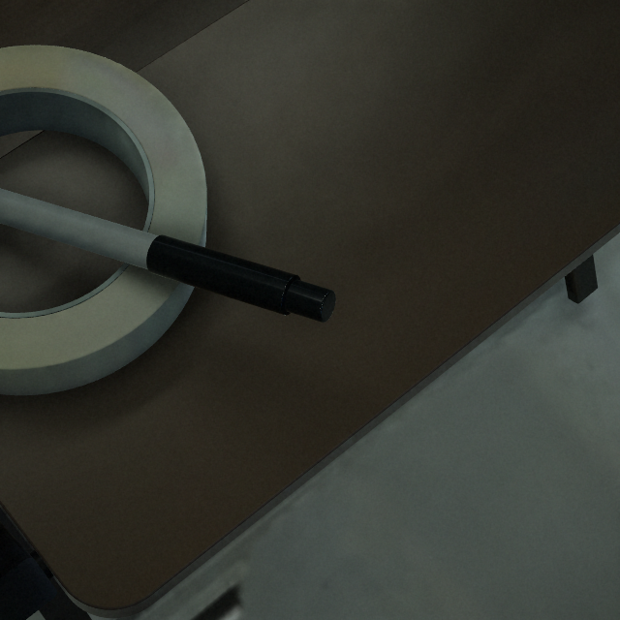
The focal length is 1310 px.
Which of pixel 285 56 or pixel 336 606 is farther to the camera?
pixel 336 606

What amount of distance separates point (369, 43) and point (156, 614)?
33.31 inches

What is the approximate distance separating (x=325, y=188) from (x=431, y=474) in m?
0.86

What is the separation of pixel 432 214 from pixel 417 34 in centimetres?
7.3

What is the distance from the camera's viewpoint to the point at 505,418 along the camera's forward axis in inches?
51.40

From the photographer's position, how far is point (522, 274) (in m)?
0.44

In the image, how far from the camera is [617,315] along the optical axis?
1358 mm

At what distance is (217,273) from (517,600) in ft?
3.05

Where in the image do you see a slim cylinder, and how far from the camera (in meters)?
[66, 232], 0.399 meters

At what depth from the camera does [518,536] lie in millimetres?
1258

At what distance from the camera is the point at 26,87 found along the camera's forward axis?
0.42m

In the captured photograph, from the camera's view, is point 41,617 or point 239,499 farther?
point 41,617

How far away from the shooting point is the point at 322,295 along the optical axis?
1.202ft

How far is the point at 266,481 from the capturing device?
1.318 ft

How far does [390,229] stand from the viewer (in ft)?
1.44

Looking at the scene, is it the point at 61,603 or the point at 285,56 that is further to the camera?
the point at 61,603

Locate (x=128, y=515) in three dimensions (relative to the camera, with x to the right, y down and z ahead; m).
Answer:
(-0.055, 0.062, 0.395)

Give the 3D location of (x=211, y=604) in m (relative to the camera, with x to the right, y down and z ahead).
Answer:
(-0.091, 0.272, 1.216)
